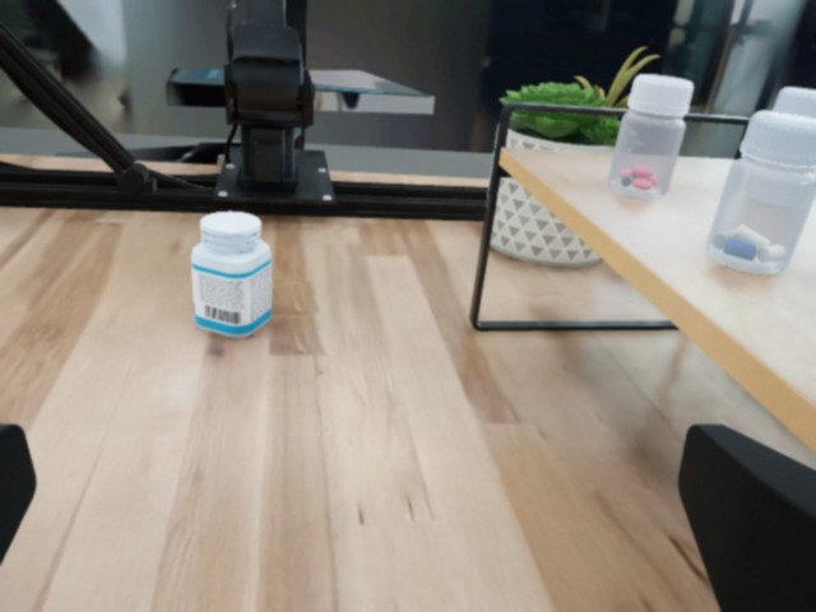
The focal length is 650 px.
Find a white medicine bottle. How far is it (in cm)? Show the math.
Pixel: (223, 300)
Edges: (231, 252), (231, 336)
Size in the image = 336 - 252 = 84 px
Physical size ~ 6.2 cm
Distance = focal length * physical size / size in the image = 650 * 6.2 / 84 = 48.0 cm
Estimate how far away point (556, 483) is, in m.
0.366
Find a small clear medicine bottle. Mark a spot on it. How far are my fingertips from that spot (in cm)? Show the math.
Where the fingertips would meet: pixel (357, 463), depth ~ 8.1 cm
Small clear medicine bottle: pixel (770, 216), depth ~ 26.2 cm
Ahead = object depth - fingertip depth = 26.2 - 8.1 = 18.1 cm
Right of the fingertips ~ 15.3 cm
Down from the fingertips ~ -5.6 cm
Total distance = sqrt(ahead**2 + right**2 + down**2) = sqrt(18.1**2 + 15.3**2 + (-5.6)**2) = 24.4 cm
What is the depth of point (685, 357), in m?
0.511
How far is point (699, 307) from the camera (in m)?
0.240
